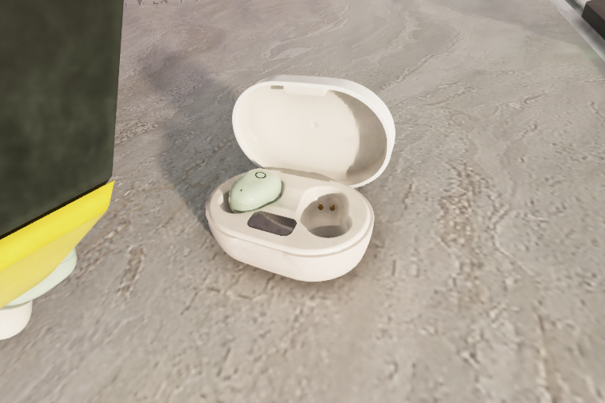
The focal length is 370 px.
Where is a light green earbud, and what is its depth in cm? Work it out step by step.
Position in the image: (247, 195)
Opposite edges: (228, 194), (281, 185)
Apparent span = √((281 - 228)² + (194 - 185)²) = 54 px
True span ≈ 1.9 cm
Distance = focal length · true span / apparent span = 370 · 1.9 / 54 = 13.0 cm
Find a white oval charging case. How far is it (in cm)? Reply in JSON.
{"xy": [317, 131], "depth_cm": 14.0}
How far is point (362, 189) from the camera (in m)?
0.159
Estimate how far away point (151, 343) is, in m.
0.115
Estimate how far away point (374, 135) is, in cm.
12.8
